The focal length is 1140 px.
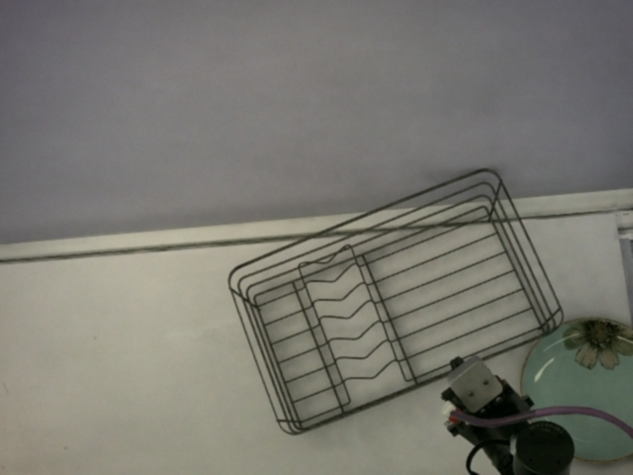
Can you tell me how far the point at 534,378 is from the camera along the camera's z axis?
5.163 ft

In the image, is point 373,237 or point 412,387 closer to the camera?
point 412,387

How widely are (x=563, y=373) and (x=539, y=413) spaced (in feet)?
1.858

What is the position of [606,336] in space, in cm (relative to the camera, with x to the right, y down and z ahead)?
(40.4, 13.8, 158.2)

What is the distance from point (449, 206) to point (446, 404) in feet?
1.988

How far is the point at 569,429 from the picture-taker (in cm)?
154.9

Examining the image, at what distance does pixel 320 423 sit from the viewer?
1546 mm

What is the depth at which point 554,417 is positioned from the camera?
155.6 cm

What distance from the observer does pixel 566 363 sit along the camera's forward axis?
158.0 cm

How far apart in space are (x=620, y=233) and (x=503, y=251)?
18.3cm

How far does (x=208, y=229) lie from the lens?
173.1 cm

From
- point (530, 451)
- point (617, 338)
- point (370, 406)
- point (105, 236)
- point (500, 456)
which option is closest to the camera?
point (530, 451)

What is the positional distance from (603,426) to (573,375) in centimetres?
7.9

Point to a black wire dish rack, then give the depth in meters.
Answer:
[421,384], 1.521 meters

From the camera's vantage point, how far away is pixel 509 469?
1175 mm

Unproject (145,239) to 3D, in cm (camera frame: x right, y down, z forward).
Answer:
(-26.1, 0.4, 173.7)

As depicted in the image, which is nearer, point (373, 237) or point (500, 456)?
point (500, 456)

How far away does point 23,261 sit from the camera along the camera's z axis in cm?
175.8
